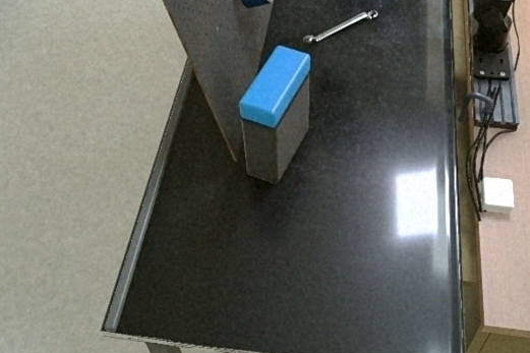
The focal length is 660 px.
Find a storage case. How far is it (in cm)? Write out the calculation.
Pixel: (280, 111)
Edges: (272, 183), (276, 47)
Size in pixels = √((276 - 272)² + (183 - 47)²) = 136 px
True size ≈ 23.9 cm
Depth = focal length × true size / size in pixels = 660 × 23.9 / 136 = 116.0 cm
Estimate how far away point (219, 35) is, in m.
1.157
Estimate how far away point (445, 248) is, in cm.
109.1
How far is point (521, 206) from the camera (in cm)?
115.6
